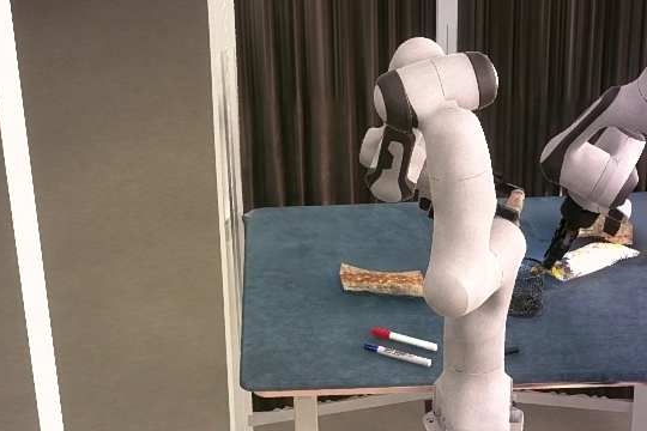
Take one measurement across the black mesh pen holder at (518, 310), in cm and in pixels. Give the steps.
Real size ≈ 12.4 cm
Edge pixels: (523, 318), (537, 259)
Apparent size = √((537 − 523)² + (318 − 259)²) = 61 px
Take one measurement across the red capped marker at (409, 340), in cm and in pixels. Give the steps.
Real size ≈ 10.3 cm
Edge pixels: (389, 335), (437, 348)
Apparent size = √((437 − 389)² + (348 − 335)²) = 50 px
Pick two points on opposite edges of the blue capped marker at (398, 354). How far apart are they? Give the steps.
Real size ≈ 11.5 cm
Edge pixels: (377, 349), (431, 363)
Apparent size = √((431 − 377)² + (363 − 349)²) = 56 px
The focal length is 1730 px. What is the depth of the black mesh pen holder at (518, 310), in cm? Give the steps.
Depth = focal length × real size ÷ apparent size = 1730 × 12.4 ÷ 61 = 351.7 cm
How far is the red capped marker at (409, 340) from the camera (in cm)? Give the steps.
Depth = focal length × real size ÷ apparent size = 1730 × 10.3 ÷ 50 = 356.4 cm
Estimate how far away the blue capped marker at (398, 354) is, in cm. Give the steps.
Depth = focal length × real size ÷ apparent size = 1730 × 11.5 ÷ 56 = 355.3 cm
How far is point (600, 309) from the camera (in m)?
3.576
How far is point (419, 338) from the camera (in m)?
3.512
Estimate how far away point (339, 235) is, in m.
3.896
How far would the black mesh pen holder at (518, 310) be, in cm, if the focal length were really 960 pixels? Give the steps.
Depth = focal length × real size ÷ apparent size = 960 × 12.4 ÷ 61 = 195.1 cm
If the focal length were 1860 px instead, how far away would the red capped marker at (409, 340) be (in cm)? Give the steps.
Depth = focal length × real size ÷ apparent size = 1860 × 10.3 ÷ 50 = 383.2 cm
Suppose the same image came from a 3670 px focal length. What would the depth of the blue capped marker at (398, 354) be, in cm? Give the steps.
Depth = focal length × real size ÷ apparent size = 3670 × 11.5 ÷ 56 = 753.7 cm
